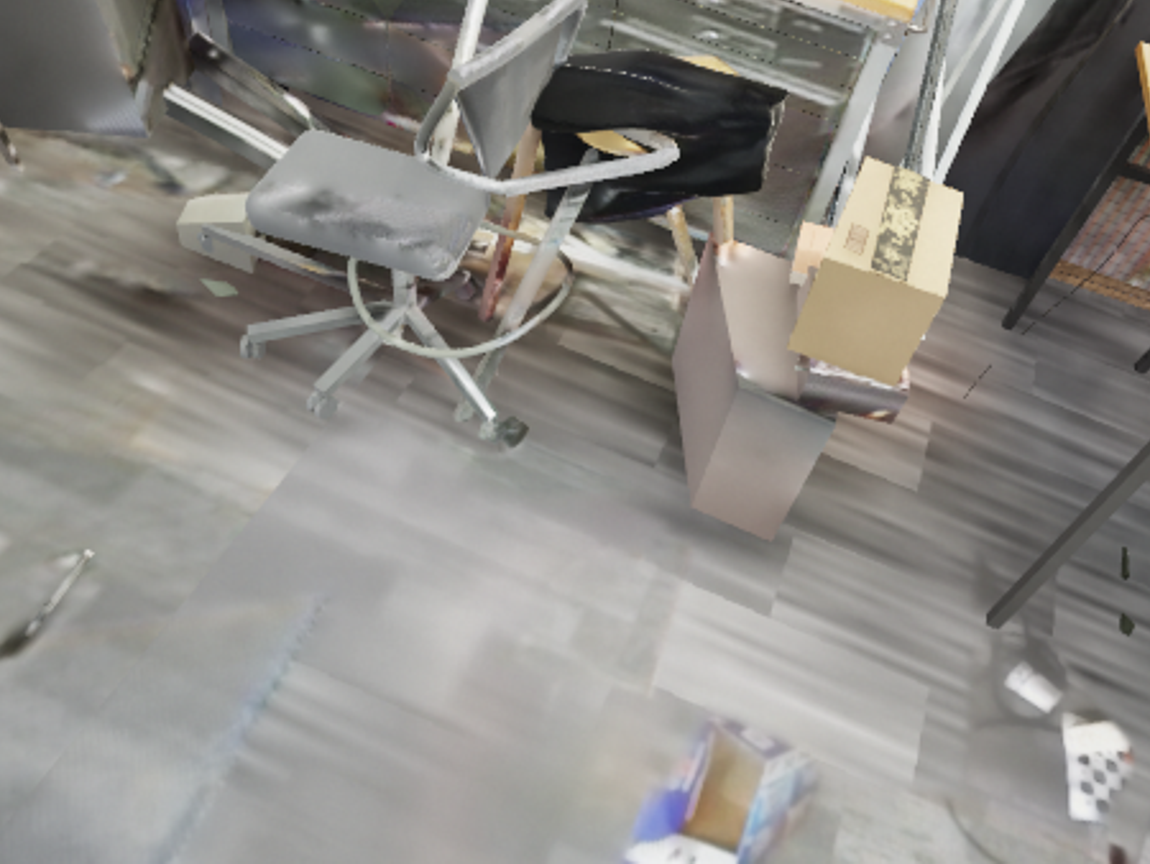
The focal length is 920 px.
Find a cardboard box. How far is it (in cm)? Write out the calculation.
Position in the image: (880, 233)
Endpoints: (845, 370), (925, 176)
Span in the image = sqrt((925 - 845)**2 + (370 - 176)**2) = 210 px
Actual span ~ 40.8 cm
Depth = focal length * actual span / span in the image = 920 * 40.8 / 210 = 178.7 cm
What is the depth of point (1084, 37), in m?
2.381
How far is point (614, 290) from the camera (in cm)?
260.1
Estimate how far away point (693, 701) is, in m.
1.880
